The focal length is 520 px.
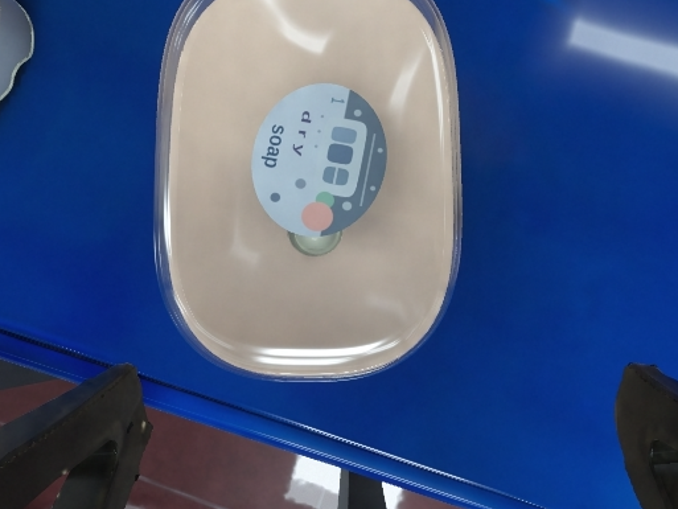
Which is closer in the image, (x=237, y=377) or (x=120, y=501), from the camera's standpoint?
(x=120, y=501)

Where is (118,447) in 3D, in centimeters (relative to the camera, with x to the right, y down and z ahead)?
(-3.8, 3.3, 9.0)

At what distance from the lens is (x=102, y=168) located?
0.31m

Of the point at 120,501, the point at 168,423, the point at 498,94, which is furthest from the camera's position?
the point at 168,423

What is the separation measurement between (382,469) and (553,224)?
168mm

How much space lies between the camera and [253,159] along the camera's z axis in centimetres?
14.5

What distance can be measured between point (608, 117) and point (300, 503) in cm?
94.5

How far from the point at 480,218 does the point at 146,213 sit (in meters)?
0.19

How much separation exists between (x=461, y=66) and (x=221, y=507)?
3.230ft

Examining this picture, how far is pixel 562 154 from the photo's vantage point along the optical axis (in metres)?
0.30

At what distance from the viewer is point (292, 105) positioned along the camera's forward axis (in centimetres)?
14.6

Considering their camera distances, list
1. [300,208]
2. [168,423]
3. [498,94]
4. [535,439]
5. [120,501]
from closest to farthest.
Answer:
[120,501] → [300,208] → [535,439] → [498,94] → [168,423]

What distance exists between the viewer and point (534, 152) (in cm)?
30.1

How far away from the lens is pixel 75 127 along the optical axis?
31.0 cm

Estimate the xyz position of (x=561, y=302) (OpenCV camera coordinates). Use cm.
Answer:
(12.6, 2.7, 28.9)

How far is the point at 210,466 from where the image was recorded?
1.03 meters

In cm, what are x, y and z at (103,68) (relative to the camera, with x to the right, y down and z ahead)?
(-14.1, -11.2, 31.4)

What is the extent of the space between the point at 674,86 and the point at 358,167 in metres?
0.27

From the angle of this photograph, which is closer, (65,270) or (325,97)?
(325,97)

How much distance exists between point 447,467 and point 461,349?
2.50 inches

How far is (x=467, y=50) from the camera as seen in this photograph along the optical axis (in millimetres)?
310

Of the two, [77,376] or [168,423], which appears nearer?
[77,376]

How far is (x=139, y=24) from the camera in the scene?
31.8 cm
